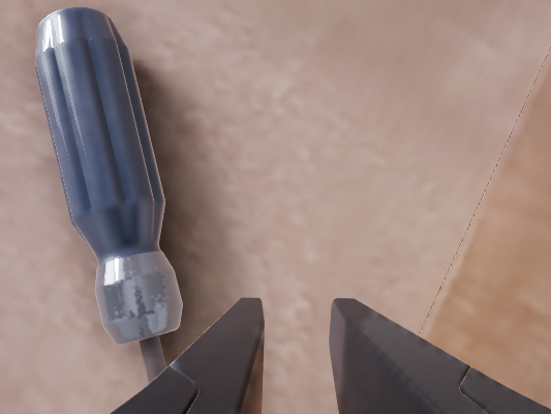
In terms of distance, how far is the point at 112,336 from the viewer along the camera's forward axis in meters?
0.15

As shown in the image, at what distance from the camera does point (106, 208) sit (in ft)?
0.50

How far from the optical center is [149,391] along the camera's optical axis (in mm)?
65

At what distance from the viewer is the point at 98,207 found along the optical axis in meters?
0.15

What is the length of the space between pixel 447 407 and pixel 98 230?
0.369 ft

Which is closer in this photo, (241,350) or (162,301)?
(241,350)

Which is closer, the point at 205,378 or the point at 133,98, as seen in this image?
the point at 205,378

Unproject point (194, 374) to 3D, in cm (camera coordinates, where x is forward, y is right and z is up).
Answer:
(7.1, -1.0, -2.1)

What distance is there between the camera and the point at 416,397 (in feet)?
0.22

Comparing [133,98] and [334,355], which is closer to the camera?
[334,355]

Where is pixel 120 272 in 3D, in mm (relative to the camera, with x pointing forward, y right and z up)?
(151, -41, -17)

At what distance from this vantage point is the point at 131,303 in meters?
0.15

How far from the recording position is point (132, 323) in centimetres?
14.9

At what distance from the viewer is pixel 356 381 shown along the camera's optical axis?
89 mm

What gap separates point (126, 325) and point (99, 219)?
29 millimetres

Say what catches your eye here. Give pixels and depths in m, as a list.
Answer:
- blue handled screwdriver (103, 112): 0.157 m

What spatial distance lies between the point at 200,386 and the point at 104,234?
0.09 meters
